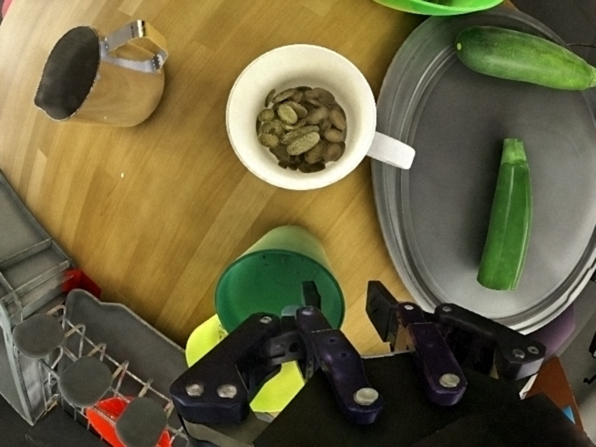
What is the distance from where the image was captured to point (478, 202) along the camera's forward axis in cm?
20.6

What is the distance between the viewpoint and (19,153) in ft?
0.728

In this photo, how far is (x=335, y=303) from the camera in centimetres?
16.6

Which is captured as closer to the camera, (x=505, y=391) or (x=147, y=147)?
(x=505, y=391)

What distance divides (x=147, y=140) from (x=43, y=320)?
0.199m

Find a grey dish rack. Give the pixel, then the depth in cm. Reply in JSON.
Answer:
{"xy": [46, 332], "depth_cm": 16.1}

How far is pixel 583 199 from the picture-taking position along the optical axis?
0.193 meters

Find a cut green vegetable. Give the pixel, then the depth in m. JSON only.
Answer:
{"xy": [513, 189], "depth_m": 0.172}

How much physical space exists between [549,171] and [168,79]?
37.0 centimetres

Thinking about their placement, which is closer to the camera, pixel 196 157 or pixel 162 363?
pixel 196 157

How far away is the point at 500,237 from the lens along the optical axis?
183 mm

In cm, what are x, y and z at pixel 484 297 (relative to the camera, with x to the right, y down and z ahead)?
(19.0, 7.5, 22.9)

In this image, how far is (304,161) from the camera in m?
0.184

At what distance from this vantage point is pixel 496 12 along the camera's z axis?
147 mm

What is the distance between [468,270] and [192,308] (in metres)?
0.270

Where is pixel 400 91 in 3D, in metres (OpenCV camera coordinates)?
(0.077, -0.099, 0.180)

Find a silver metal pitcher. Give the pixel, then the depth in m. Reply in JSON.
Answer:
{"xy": [106, 89], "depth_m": 0.134}

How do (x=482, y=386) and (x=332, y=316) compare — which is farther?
(x=332, y=316)

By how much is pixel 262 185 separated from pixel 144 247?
5.27 inches

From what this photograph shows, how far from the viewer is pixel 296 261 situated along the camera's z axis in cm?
22.9

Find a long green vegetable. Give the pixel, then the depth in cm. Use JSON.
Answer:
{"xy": [528, 63], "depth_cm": 13.5}
